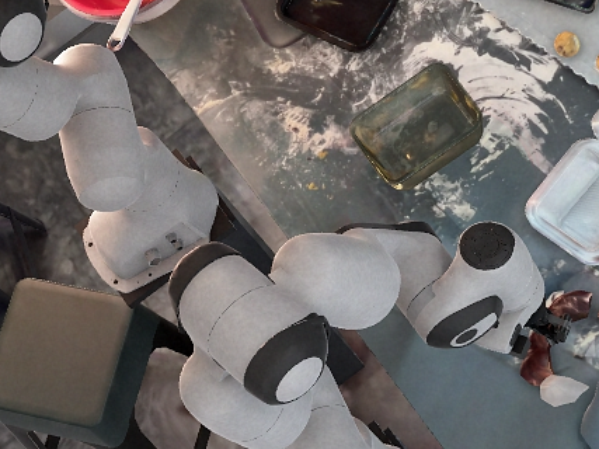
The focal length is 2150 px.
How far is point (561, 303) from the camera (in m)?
3.065
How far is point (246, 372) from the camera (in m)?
2.437
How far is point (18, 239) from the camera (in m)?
4.143
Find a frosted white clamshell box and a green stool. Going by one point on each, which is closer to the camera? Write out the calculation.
Frosted white clamshell box: pixel (595, 204), depth ≈ 311.9 cm
Green stool: pixel (70, 338), depth ≈ 365.9 cm
Depths: 311.9 < 365.9
Closer: frosted white clamshell box
